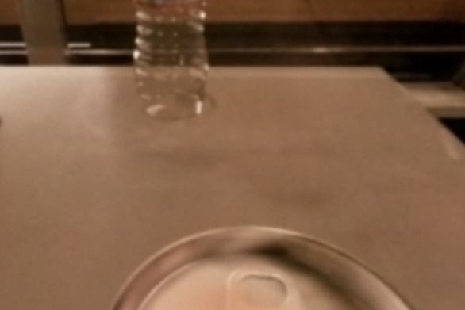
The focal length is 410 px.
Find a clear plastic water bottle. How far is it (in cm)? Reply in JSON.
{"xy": [165, 11], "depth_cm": 32.4}
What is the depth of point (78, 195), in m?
0.296
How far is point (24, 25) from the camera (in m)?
0.500
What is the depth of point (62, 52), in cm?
52.0
